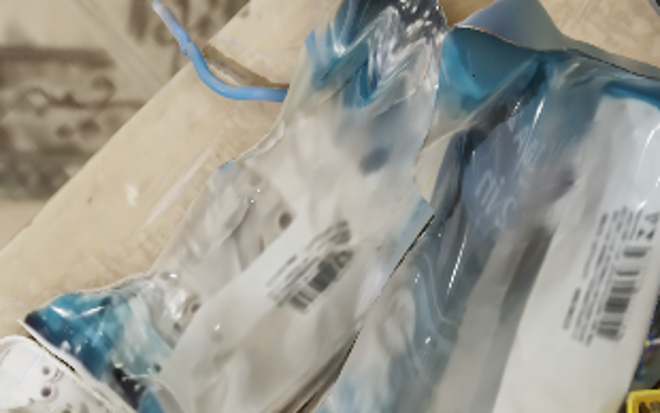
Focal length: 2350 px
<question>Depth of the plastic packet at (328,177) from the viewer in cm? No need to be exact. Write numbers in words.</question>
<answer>eighty-four centimetres</answer>
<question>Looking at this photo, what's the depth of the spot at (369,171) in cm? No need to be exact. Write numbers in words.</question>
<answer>eighty-four centimetres</answer>
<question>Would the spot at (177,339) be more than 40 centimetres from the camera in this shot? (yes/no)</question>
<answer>yes</answer>
